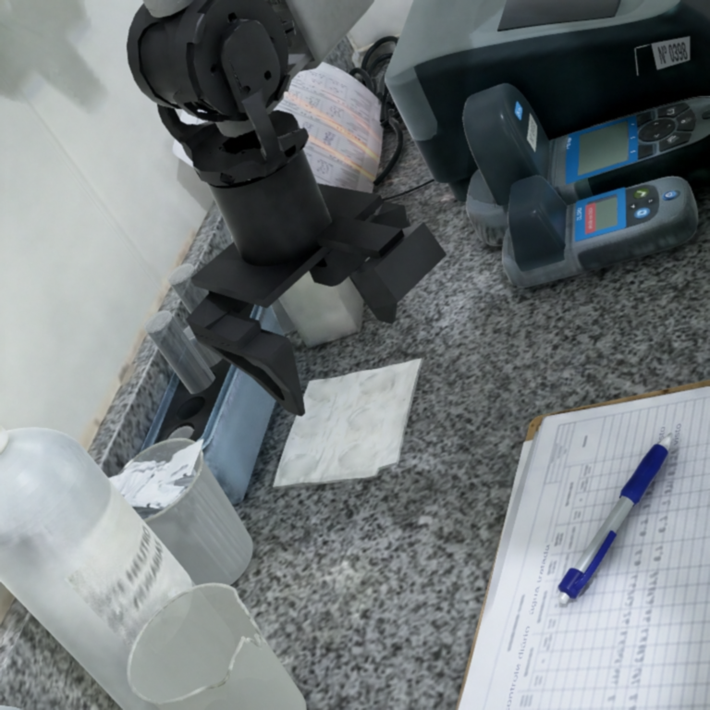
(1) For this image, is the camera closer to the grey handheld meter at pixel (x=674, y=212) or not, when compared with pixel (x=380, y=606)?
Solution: no
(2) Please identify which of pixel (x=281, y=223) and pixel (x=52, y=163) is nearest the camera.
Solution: pixel (x=281, y=223)
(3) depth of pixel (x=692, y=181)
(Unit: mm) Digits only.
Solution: 920
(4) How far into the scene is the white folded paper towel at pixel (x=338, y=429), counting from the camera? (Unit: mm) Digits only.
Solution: 905
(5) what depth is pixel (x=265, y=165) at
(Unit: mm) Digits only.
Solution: 607
